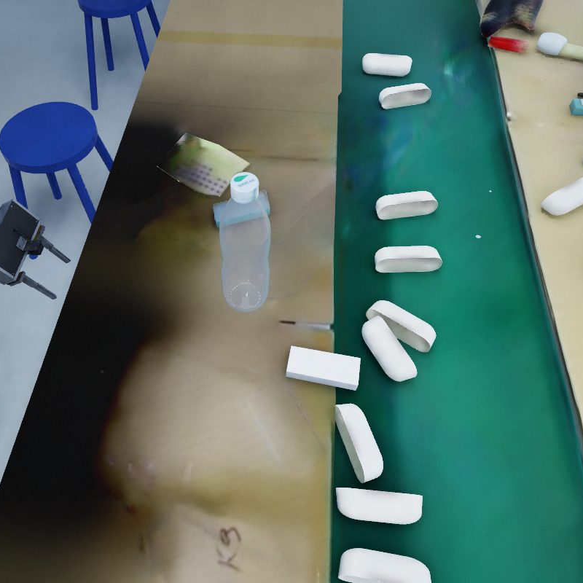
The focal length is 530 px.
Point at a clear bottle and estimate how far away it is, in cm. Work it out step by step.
Position in the image: (251, 275)
Edge pixels: (221, 254), (268, 254)
Size in pixels = 268 - 221 = 47 px
Real size: about 6.8 cm
Depth = focal length * real size / size in pixels = 530 * 6.8 / 47 = 76.7 cm
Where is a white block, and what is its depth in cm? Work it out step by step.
Position in the image: (316, 370)
Edge pixels: (288, 361), (359, 374)
Size in pixels = sqrt((359 - 288)^2 + (374 - 361)^2) = 72 px
Real size: about 10.4 cm
Depth = focal length * real size / size in pixels = 530 * 10.4 / 72 = 76.6 cm
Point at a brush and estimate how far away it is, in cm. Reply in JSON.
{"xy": [546, 39], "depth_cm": 119.5}
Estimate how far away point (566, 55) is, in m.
1.196
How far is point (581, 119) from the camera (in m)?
1.094
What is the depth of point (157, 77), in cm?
125.0
